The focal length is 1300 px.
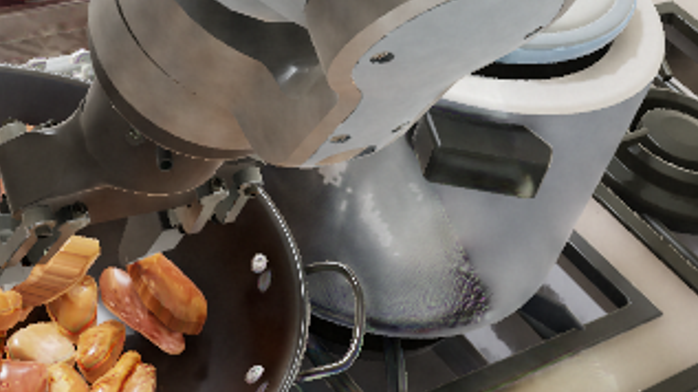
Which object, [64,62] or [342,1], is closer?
[342,1]

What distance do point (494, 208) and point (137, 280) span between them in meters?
0.205

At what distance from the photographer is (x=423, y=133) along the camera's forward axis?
688 mm

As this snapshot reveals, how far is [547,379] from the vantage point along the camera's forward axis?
85.5cm

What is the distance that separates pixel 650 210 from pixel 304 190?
0.427m

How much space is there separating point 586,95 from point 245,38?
43.4 cm

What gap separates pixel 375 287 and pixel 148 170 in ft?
1.288

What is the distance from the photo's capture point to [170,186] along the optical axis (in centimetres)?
41.0

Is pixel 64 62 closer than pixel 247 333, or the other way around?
pixel 247 333

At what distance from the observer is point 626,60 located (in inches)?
29.89

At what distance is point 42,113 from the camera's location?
2.564 ft

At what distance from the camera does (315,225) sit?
76.4 cm

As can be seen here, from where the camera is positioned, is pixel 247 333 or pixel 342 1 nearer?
pixel 342 1

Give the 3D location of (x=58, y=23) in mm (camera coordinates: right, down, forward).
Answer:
(-470, -279, 2099)

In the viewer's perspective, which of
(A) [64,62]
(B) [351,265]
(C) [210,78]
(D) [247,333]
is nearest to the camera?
(C) [210,78]

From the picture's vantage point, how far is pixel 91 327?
731mm

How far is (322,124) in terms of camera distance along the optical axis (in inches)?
11.86

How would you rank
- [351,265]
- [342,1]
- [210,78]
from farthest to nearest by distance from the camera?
[351,265], [210,78], [342,1]

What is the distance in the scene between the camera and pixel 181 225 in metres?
0.497

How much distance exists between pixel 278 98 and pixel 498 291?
1.679 feet

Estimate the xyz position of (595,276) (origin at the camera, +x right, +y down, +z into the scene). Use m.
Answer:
(0.178, 0.058, 0.952)

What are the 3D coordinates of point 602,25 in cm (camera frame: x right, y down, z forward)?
(14.2, -9.6, 74.5)

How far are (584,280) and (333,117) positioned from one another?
27.75 inches
